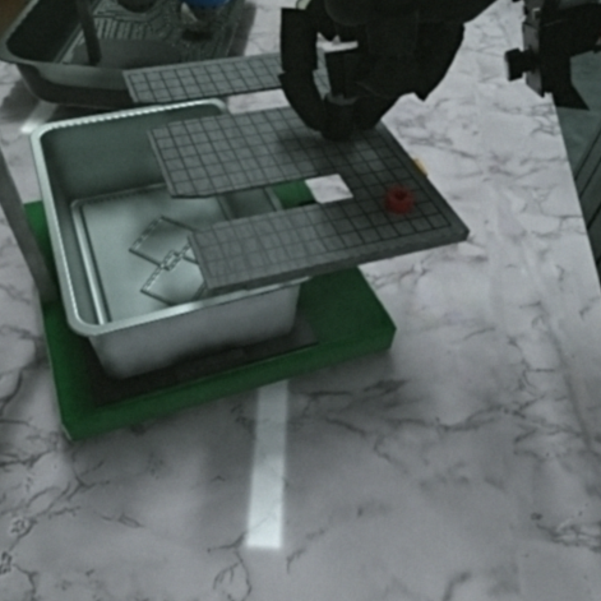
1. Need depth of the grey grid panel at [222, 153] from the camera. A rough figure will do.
41 centimetres, roughly.
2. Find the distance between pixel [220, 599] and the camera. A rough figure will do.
Looks like 34 centimetres.
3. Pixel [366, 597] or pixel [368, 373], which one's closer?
Pixel [366, 597] is nearer.
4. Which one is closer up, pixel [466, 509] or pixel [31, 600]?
Pixel [31, 600], I think.
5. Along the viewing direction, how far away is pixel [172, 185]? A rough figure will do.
It's roughly 38 centimetres from the lens.
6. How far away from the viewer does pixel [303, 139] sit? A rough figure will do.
Depth: 43 centimetres.
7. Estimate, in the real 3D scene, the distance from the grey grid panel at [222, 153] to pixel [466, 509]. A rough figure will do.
Estimated: 29 centimetres.
